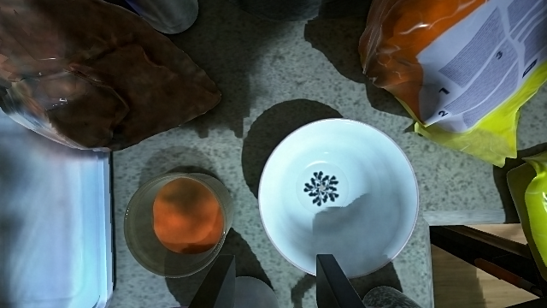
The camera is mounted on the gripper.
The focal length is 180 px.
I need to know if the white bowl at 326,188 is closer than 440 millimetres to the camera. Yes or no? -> yes
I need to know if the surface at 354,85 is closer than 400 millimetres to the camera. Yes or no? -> yes
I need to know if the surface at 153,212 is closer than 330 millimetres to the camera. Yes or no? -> yes
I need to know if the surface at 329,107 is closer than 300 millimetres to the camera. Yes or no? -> yes
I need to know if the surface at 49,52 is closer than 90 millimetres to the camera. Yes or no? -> no
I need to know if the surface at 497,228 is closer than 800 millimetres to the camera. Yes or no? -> no
